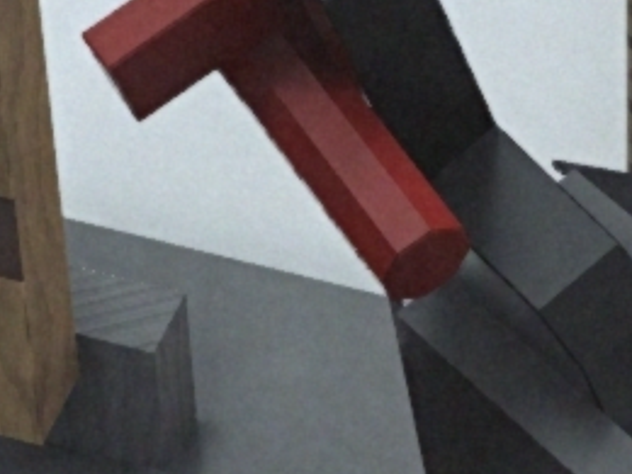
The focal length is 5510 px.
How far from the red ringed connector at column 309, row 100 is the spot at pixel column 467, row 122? roughly 0.022m
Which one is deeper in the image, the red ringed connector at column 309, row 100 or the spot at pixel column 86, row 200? the spot at pixel column 86, row 200
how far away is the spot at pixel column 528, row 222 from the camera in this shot roughly 0.500m
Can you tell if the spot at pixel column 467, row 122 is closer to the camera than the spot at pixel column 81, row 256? yep
